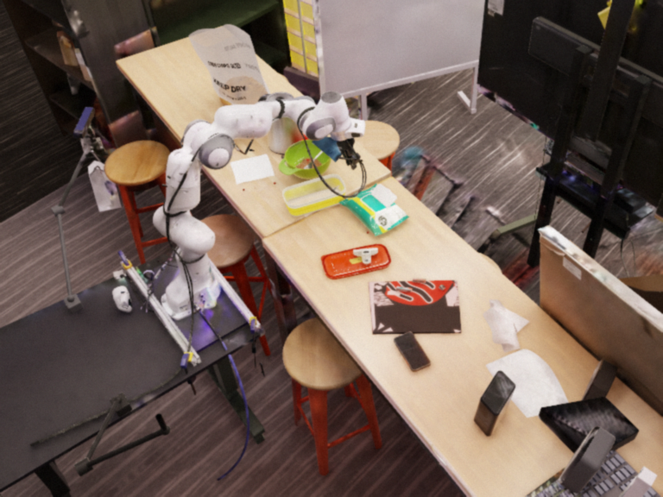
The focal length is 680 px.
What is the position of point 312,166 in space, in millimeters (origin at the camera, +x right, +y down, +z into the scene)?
(-78, -329, 2754)

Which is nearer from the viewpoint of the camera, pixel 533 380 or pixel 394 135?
pixel 533 380

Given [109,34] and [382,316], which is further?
[109,34]

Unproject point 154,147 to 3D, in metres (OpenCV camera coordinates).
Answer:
(-0.893, -0.511, 3.441)

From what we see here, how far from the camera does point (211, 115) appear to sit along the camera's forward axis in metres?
3.081

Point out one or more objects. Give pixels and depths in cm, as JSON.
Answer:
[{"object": "red food tub lid", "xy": [336, 267], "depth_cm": 239.6}, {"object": "stool", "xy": [329, 361], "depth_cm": 251.0}, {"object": "white crumpled napkin", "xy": [500, 316], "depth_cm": 222.6}, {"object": "green wipes package", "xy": [379, 222], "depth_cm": 250.1}, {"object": "translucent plastic bag", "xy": [239, 87], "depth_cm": 295.2}]

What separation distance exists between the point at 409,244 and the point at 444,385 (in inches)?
23.19

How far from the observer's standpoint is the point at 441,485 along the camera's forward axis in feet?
9.291

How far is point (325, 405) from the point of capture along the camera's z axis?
2576 mm

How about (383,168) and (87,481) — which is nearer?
(383,168)

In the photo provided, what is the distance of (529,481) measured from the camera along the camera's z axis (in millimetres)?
1849

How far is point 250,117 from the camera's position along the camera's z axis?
7.174 ft

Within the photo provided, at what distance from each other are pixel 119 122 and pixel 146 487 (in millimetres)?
2002

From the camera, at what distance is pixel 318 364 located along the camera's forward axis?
8.221 ft

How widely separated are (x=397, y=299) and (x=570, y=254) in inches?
24.31

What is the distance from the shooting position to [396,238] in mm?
2492

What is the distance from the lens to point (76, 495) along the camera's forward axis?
2915mm

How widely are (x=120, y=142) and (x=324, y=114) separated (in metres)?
1.986
